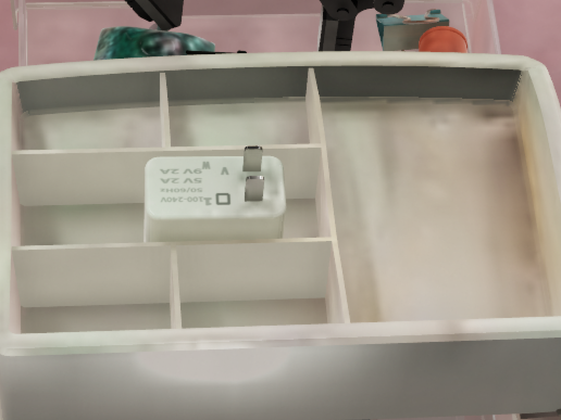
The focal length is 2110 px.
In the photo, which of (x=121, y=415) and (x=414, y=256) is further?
(x=414, y=256)

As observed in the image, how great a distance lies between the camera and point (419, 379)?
2.403ft

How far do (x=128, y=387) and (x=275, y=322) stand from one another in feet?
0.24

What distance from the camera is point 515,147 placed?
2.693 ft

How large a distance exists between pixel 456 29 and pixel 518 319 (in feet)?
0.73

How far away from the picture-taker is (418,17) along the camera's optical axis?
36.34 inches

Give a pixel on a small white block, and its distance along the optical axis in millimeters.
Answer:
(195, 188), 741 millimeters

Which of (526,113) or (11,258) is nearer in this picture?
(11,258)

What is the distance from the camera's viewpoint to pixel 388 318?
2.539ft

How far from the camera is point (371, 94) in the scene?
82.8cm

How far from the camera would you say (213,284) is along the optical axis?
76.4 cm

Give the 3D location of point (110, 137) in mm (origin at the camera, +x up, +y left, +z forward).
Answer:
(28, 65, 812)

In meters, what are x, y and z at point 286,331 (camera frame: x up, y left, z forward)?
(-0.041, -0.002, 0.705)

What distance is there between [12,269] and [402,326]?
0.14m

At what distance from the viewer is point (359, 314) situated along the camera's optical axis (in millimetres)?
774

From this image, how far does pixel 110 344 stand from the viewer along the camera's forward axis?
2.289 feet

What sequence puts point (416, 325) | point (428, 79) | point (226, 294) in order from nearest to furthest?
point (416, 325) < point (226, 294) < point (428, 79)

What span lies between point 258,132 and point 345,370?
0.431 ft
